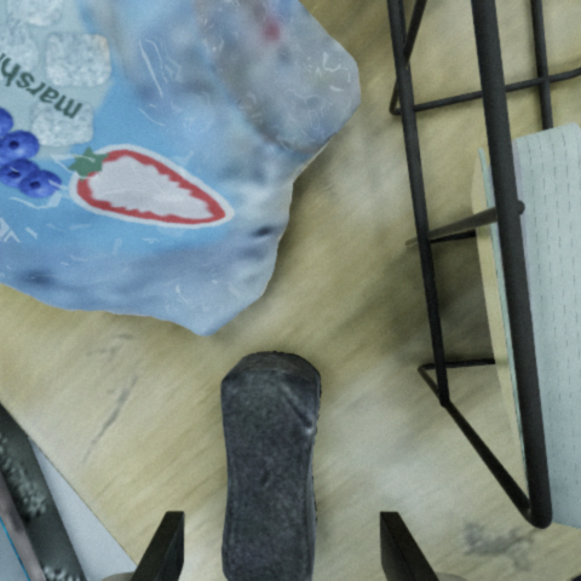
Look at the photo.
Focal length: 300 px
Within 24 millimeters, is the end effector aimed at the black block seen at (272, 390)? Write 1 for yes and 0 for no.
0
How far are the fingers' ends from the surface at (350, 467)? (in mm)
about 64 millimeters
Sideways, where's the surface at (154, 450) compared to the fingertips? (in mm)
82 millimeters to the left
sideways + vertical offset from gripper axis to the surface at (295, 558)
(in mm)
8 millimeters to the right, then 37 millimeters down
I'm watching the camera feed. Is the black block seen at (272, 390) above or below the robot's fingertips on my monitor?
above
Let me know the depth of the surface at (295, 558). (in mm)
about 157 millimeters
